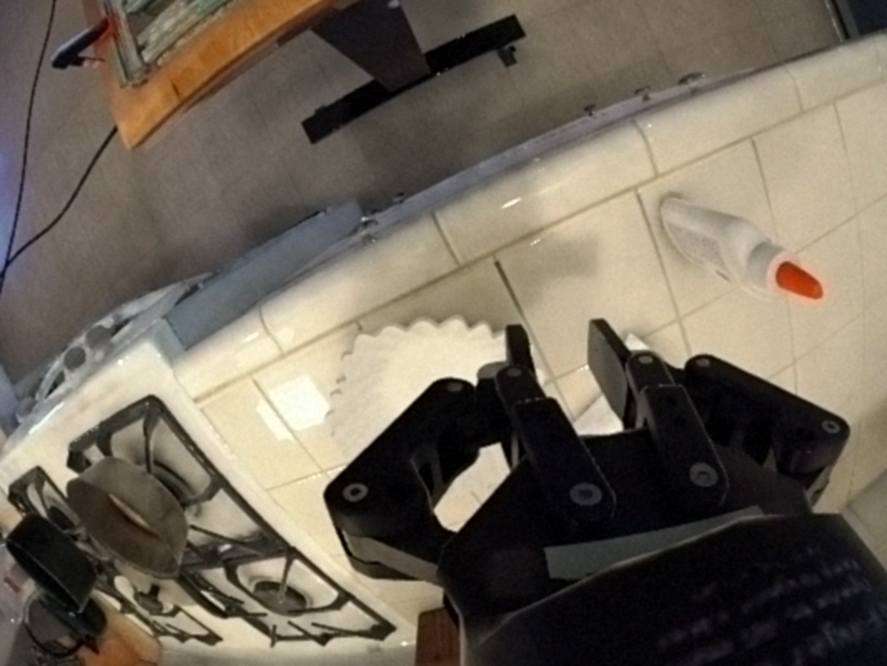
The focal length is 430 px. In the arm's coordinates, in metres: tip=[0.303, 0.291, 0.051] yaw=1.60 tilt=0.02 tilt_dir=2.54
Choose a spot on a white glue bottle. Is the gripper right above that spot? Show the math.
White glue bottle: pixel (693, 228)
Going straight down, the gripper lands at: (519, 266)
Error right in the picture ≈ 0.104 m
Error up in the picture ≈ 0.031 m
Picture right, in the arm's axes = (cos(yaw), sin(yaw)) = (cos(1.60), sin(1.60)) = (-0.029, 1.000)
Picture up, in the arm's axes = (-sin(yaw), cos(yaw)) = (-1.000, -0.029)
Move = error right × picture right + error up × picture up = 0.104 × (-0.029, 1.000) + 0.031 × (-1.000, -0.029) = (-0.034, 0.103) m
Target = tip + move = (0.303, 0.291) + (-0.034, 0.103) = (0.269, 0.394) m
Distance to move = √((-0.034)² + 0.103²) = 0.108 m
Lined up (within 0.02 m)? 0.108 ≥ 0.02, so no
